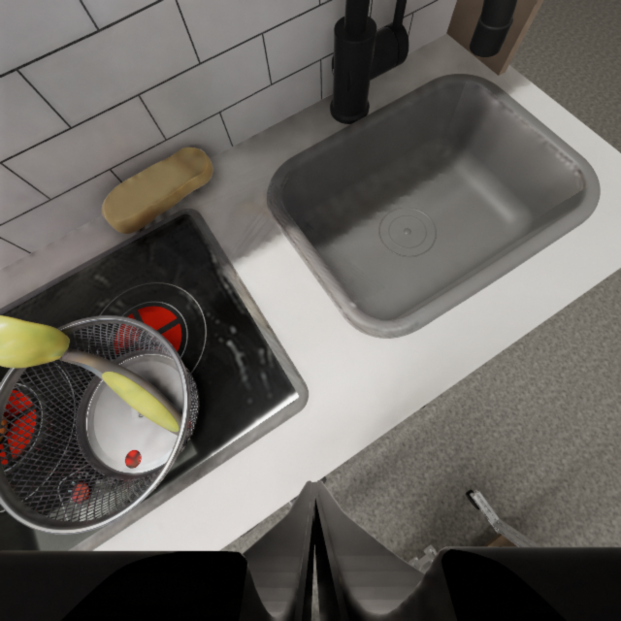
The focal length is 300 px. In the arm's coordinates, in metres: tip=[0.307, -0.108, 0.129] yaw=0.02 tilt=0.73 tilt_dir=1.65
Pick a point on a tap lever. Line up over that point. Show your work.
Tap lever: at (402, 52)
Where the gripper would land: (319, 452)
Error right in the image ≈ 0.072 m
Error up in the image ≈ 0.309 m
Image right, in the arm's axes = (cos(yaw), sin(yaw)) = (cos(0.02), sin(0.02)) = (1.000, 0.020)
Image up, in the arm's axes = (-sin(yaw), cos(yaw)) = (-0.020, 1.000)
Move = error right * image right + error up * image up = 0.072 * (1.000, 0.020) + 0.309 * (-0.020, 1.000) = (0.066, 0.310) m
Target = tip + move = (0.307, -0.108) + (0.066, 0.310) = (0.373, 0.202) m
Distance to move = sqrt(0.066^2 + 0.310^2) = 0.317 m
Already lined up (within 0.02 m)? 0.317 >= 0.02, so no
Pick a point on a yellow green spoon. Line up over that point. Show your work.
Yellow green spoon: at (16, 337)
Where the gripper would land: (319, 452)
Error right in the image ≈ -0.151 m
Error up in the image ≈ 0.063 m
Image right, in the arm's axes = (cos(yaw), sin(yaw)) = (cos(0.02), sin(0.02)) = (1.000, 0.020)
Image up, in the arm's axes = (-sin(yaw), cos(yaw)) = (-0.020, 1.000)
Move = error right * image right + error up * image up = -0.151 * (1.000, 0.020) + 0.063 * (-0.020, 1.000) = (-0.152, 0.060) m
Target = tip + move = (0.307, -0.108) + (-0.152, 0.060) = (0.155, -0.048) m
Distance to move = sqrt((-0.152)^2 + 0.060^2) = 0.163 m
Already lined up (within 0.02 m)? 0.163 >= 0.02, so no
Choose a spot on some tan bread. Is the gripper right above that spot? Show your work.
Tan bread: at (135, 192)
Where the gripper would land: (319, 452)
Error right in the image ≈ -0.144 m
Error up in the image ≈ 0.192 m
Image right, in the arm's axes = (cos(yaw), sin(yaw)) = (cos(0.02), sin(0.02)) = (1.000, 0.020)
Image up, in the arm's axes = (-sin(yaw), cos(yaw)) = (-0.020, 1.000)
Move = error right * image right + error up * image up = -0.144 * (1.000, 0.020) + 0.192 * (-0.020, 1.000) = (-0.148, 0.189) m
Target = tip + move = (0.307, -0.108) + (-0.148, 0.189) = (0.159, 0.081) m
Distance to move = sqrt((-0.148)^2 + 0.189^2) = 0.240 m
Lined up (within 0.02 m)? 0.240 >= 0.02, so no
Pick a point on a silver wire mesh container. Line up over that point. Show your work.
Silver wire mesh container: at (108, 438)
Where the gripper would land: (319, 452)
Error right in the image ≈ -0.143 m
Error up in the image ≈ 0.009 m
Image right, in the arm's axes = (cos(yaw), sin(yaw)) = (cos(0.02), sin(0.02)) = (1.000, 0.020)
Image up, in the arm's axes = (-sin(yaw), cos(yaw)) = (-0.020, 1.000)
Move = error right * image right + error up * image up = -0.143 * (1.000, 0.020) + 0.009 * (-0.020, 1.000) = (-0.143, 0.006) m
Target = tip + move = (0.307, -0.108) + (-0.143, 0.006) = (0.164, -0.102) m
Distance to move = sqrt((-0.143)^2 + 0.006^2) = 0.143 m
Already lined up (within 0.02 m)? 0.143 >= 0.02, so no
